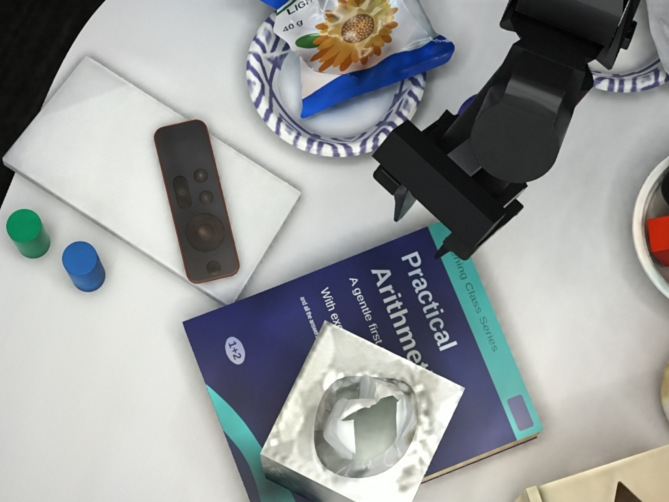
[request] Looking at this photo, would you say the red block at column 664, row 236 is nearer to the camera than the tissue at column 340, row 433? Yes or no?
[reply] no
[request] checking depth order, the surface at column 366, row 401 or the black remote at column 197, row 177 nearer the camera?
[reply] the surface at column 366, row 401
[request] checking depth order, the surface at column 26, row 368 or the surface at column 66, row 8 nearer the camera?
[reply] the surface at column 26, row 368
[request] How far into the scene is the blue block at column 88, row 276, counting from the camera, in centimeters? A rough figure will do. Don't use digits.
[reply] one hundred forty-seven centimetres
